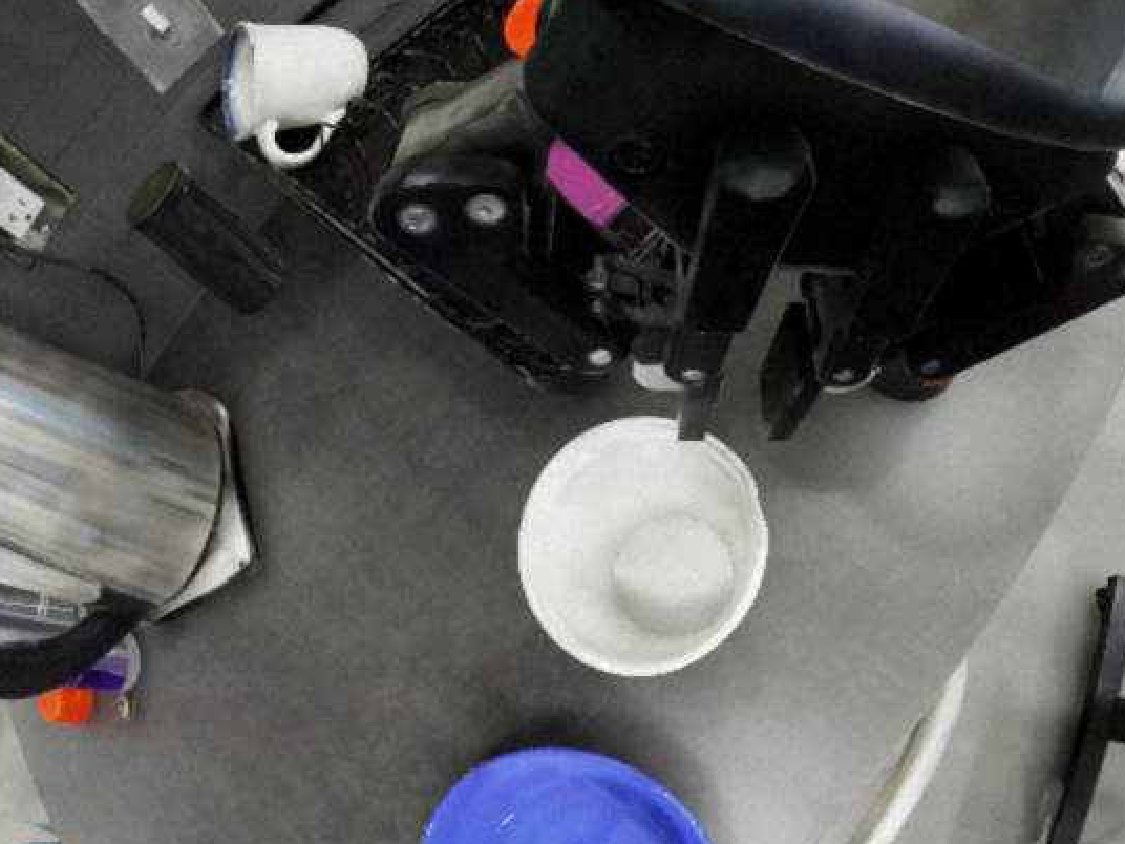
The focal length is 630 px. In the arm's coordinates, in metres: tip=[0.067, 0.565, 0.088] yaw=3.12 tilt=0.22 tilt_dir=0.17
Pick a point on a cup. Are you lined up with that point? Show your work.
Cup: pixel (616, 538)
Going straight down, the gripper lands at: (745, 519)
Offset right in the picture ≈ -0.056 m
Offset up in the picture ≈ -0.013 m
Picture right, in the arm's axes = (cos(yaw), sin(yaw)) = (cos(3.12), sin(3.12)) = (-1.000, 0.022)
Picture up, in the arm's axes = (-sin(yaw), cos(yaw)) = (-0.022, -1.000)
Move = offset right × picture right + offset up × picture up = -0.056 × (-1.000, 0.022) + (-0.013) × (-0.022, -1.000) = (0.056, 0.012) m
Target = tip + move = (0.067, 0.565) + (0.056, 0.012) = (0.123, 0.577) m
Distance to move = √(0.056² + 0.012²) = 0.057 m
Lined up (within 0.02 m)? 0.057 ≥ 0.02, so no
